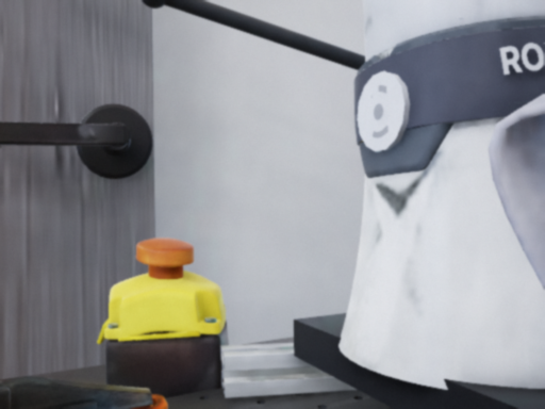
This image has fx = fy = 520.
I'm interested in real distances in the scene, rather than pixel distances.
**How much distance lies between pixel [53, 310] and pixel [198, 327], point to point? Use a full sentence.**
distance from pixel [53, 310] to pixel [198, 327] is roughly 346 millimetres

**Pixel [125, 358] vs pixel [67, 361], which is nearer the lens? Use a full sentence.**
Of pixel [125, 358] and pixel [67, 361], the lower depth value goes to pixel [125, 358].

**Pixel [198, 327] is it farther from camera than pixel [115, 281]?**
no

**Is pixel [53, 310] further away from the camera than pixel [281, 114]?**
no

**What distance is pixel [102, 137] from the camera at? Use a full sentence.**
Seen from the camera, pixel [102, 137] lies at a depth of 555 millimetres.

